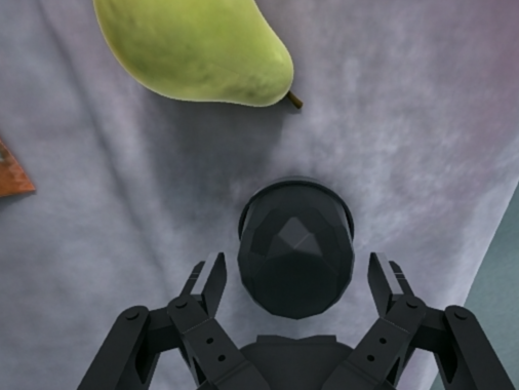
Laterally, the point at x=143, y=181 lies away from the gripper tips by 106 mm to the left.
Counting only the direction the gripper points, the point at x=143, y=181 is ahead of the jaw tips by 41 mm.
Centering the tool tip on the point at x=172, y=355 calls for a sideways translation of 123 mm to the left.
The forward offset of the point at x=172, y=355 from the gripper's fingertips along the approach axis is 44 mm.
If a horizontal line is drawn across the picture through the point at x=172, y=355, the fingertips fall above it.
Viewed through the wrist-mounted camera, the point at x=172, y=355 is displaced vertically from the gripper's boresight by 148 mm down.
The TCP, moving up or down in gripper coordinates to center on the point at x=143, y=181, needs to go 35 mm up.
